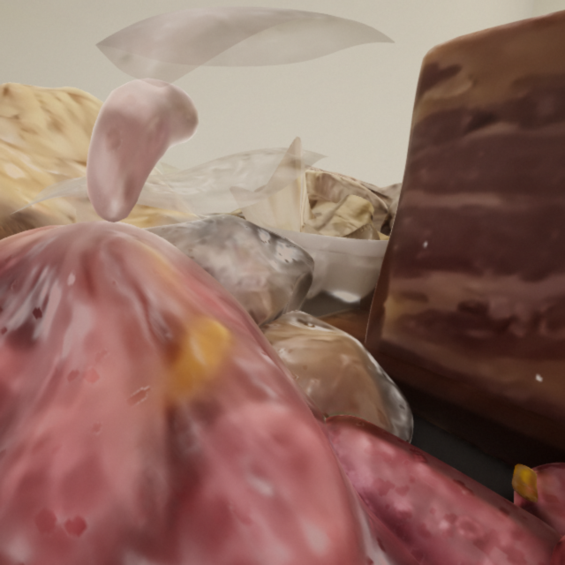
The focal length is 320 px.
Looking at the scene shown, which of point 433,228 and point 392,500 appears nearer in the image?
point 392,500

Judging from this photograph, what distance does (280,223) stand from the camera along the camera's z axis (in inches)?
13.68

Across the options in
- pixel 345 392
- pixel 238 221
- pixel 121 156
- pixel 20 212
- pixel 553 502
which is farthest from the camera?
pixel 238 221

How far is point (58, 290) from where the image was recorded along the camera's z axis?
0.090 m

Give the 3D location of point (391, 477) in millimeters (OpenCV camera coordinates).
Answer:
(39, 69, 114)

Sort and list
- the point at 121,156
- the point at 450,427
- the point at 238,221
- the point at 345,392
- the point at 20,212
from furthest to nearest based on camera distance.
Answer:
the point at 238,221
the point at 20,212
the point at 450,427
the point at 345,392
the point at 121,156

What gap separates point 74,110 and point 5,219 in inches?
5.79

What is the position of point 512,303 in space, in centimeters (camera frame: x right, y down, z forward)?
(11.0, 1.0, 15.5)

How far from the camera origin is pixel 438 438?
0.173m

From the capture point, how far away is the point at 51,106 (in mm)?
271

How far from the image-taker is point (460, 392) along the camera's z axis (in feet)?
0.569

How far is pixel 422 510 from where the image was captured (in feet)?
0.341

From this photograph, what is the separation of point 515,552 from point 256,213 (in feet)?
1.091

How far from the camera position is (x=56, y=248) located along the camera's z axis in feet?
0.317

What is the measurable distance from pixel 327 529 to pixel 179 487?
30 millimetres

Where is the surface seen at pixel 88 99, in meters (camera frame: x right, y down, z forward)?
(-0.178, -0.168, 0.297)

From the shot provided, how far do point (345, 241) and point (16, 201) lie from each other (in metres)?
0.240

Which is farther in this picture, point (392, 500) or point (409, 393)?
point (409, 393)

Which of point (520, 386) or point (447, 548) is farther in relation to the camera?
point (520, 386)

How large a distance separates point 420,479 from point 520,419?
0.251ft

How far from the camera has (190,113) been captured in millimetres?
99

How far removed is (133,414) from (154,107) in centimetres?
7.6

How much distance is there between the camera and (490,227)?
160 millimetres
